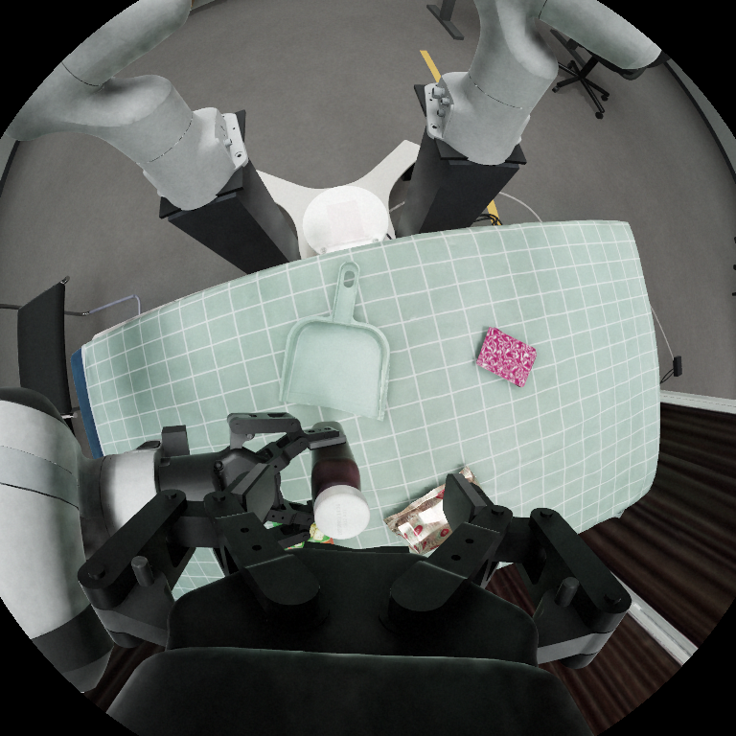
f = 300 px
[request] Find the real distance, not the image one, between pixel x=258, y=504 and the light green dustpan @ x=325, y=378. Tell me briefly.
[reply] Roughly 12.1 inches in a straight line.
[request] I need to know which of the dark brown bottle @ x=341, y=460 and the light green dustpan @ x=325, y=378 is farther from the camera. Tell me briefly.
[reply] The light green dustpan is further away.
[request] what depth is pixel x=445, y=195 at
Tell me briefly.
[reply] That's 20.6 inches.
